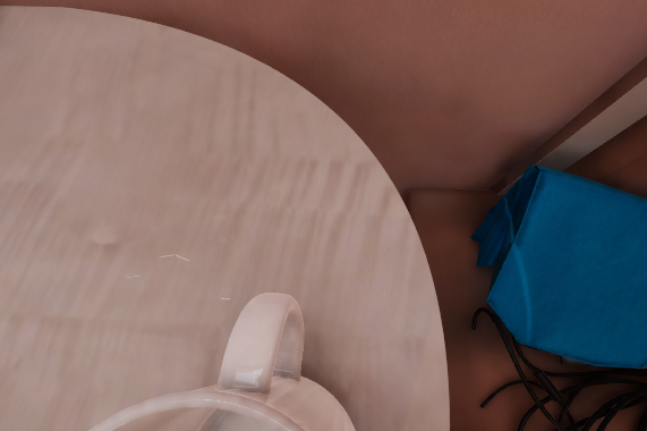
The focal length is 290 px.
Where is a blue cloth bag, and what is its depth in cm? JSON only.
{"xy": [613, 289], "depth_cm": 39.5}
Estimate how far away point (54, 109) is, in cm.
23.5
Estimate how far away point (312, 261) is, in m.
0.20
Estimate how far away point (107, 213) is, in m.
0.21
